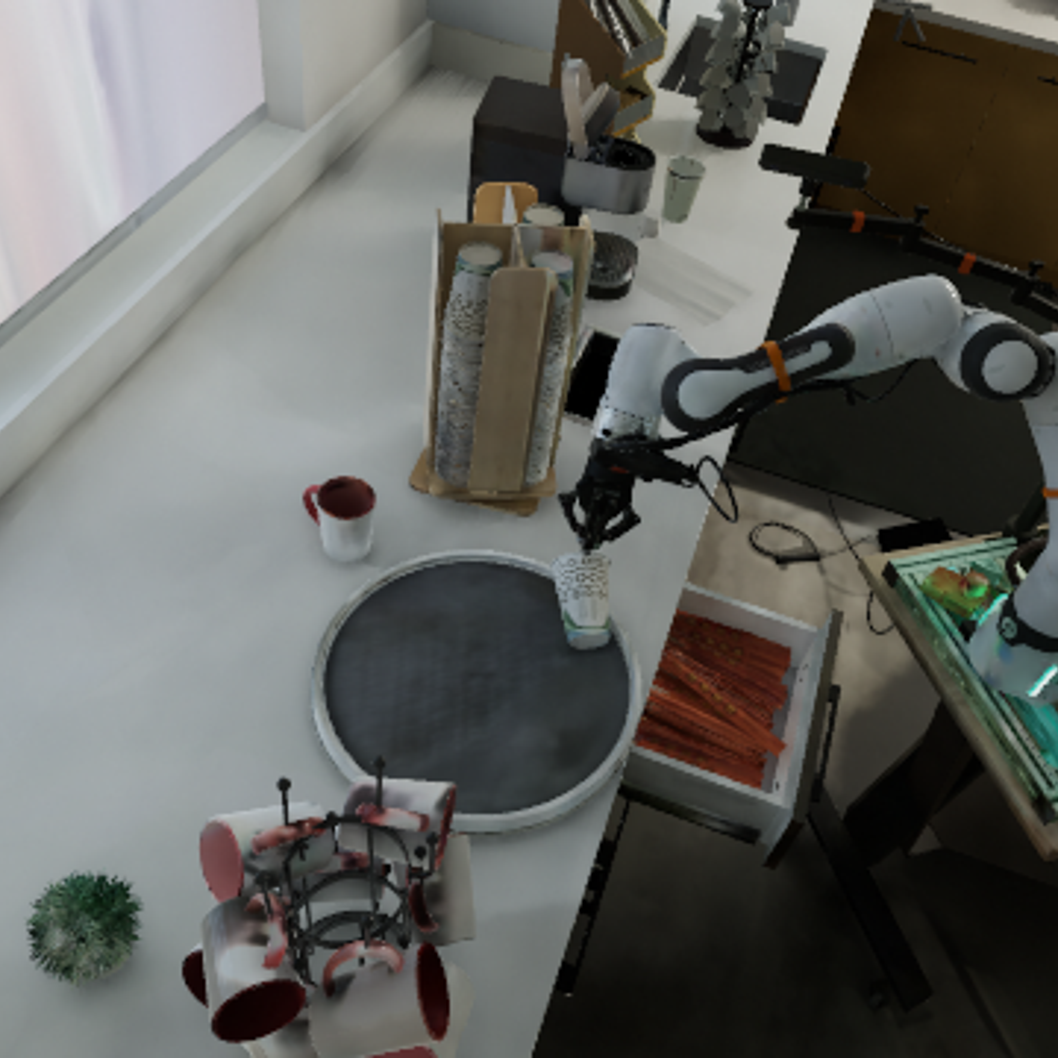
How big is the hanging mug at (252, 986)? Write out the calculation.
Real span ≈ 12.8 cm
Edge pixels: (235, 896), (263, 1037)
Span in the image = √((263 − 235)² + (1037 − 896)²) = 144 px
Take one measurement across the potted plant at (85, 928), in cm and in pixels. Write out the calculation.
Real span ≈ 11.6 cm
Edge pixels: (85, 873), (85, 984)
Span in the image = 984 − 873 = 111 px
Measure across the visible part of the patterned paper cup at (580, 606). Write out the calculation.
Real span ≈ 14.0 cm
Edge pixels: (580, 552), (580, 649)
Span in the image = 649 − 552 = 97 px
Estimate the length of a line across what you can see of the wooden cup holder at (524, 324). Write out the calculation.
Real span ≈ 50.7 cm
Edge pixels: (487, 508), (519, 182)
Span in the image = √((519 − 487)² + (508 − 182)²) = 328 px
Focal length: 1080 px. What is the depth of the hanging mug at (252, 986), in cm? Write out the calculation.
Distance = focal length × real span / span in the image = 1080 × 12.8 / 144 = 96.0 cm
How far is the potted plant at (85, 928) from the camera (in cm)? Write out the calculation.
Distance = focal length × real span / span in the image = 1080 × 11.6 / 111 = 112.9 cm
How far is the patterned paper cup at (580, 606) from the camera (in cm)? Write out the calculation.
Distance = focal length × real span / span in the image = 1080 × 14.0 / 97 = 155.9 cm
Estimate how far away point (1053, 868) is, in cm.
222.3
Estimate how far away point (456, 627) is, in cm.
157.4
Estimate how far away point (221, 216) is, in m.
2.056
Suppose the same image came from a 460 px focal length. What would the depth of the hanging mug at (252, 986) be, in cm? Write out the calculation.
Distance = focal length × real span / span in the image = 460 × 12.8 / 144 = 40.9 cm
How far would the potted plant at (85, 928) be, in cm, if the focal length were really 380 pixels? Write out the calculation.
Distance = focal length × real span / span in the image = 380 × 11.6 / 111 = 39.7 cm
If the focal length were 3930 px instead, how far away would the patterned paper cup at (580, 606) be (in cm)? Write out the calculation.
Distance = focal length × real span / span in the image = 3930 × 14.0 / 97 = 567.2 cm
